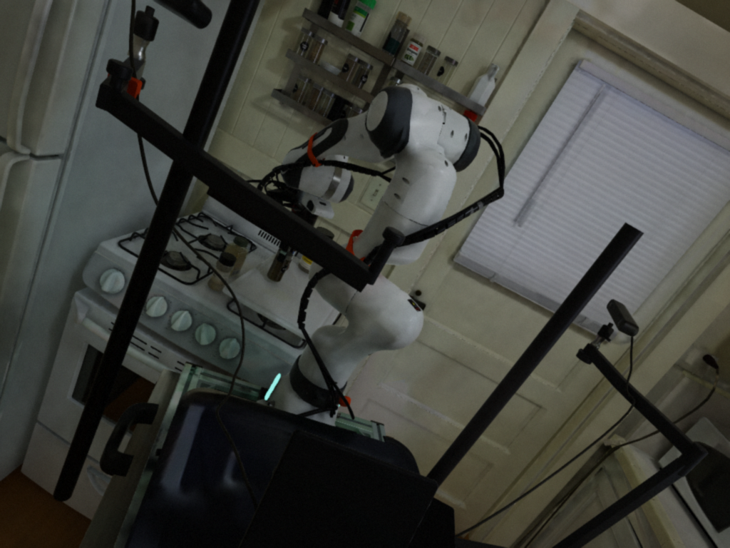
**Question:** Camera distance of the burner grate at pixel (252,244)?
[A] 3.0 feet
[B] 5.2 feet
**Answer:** [B]

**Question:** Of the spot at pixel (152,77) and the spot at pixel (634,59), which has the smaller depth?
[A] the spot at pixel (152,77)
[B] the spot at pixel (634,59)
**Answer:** [A]

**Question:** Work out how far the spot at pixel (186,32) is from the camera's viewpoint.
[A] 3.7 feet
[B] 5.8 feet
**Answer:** [A]

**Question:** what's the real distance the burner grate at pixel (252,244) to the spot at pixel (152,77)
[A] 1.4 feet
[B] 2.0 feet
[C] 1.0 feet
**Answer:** [B]

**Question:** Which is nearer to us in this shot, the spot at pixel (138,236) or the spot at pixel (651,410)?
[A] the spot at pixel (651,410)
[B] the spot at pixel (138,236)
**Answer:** [A]

